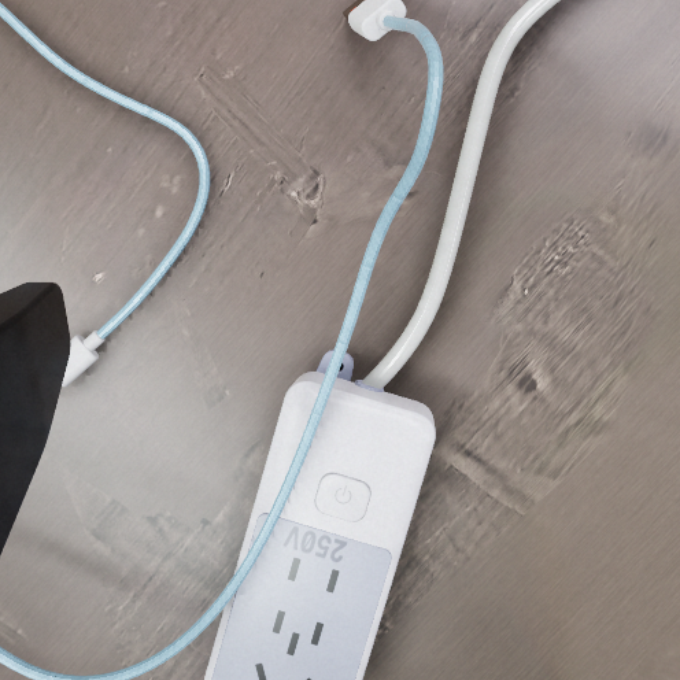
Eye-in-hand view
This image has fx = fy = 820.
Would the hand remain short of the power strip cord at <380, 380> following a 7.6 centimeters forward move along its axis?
yes
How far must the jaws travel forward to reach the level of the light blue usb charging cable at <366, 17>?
16.5 centimeters
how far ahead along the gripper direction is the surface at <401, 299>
15.4 centimeters
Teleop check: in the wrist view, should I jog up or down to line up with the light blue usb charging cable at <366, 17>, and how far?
up 1.3 centimeters
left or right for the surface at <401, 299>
right
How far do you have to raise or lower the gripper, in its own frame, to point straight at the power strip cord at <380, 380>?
down 9.7 centimeters
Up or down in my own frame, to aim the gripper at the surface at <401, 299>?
down
